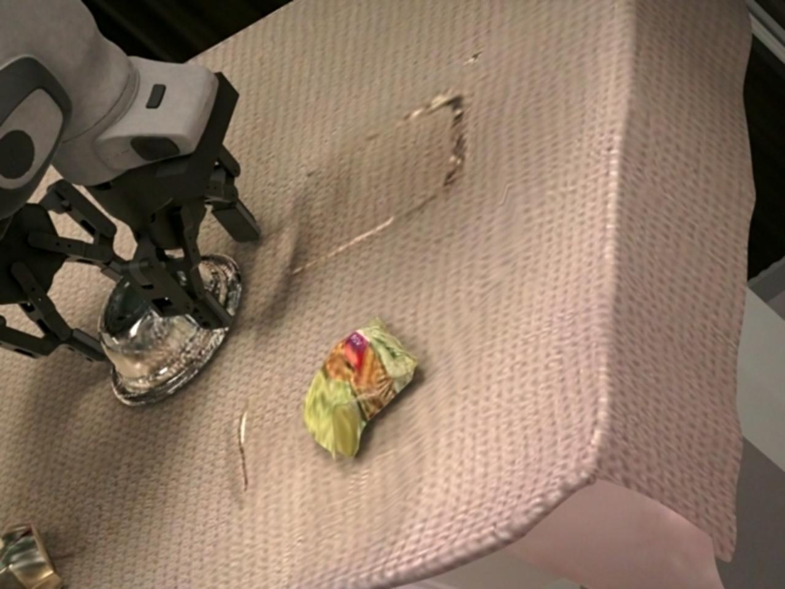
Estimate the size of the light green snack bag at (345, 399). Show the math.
True size ≈ 8.7 cm
Endpoints: (315, 440), (393, 336)
Size in the image = √((393 − 315)² + (440 − 336)²) = 130 px
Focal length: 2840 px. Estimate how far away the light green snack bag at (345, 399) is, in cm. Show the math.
Depth = focal length × true size / size in the image = 2840 × 8.7 / 130 = 190.1 cm
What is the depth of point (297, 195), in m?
2.098
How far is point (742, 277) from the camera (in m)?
1.907
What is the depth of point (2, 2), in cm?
183.3
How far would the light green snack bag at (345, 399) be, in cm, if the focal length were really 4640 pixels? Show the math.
Depth = focal length × true size / size in the image = 4640 × 8.7 / 130 = 310.5 cm
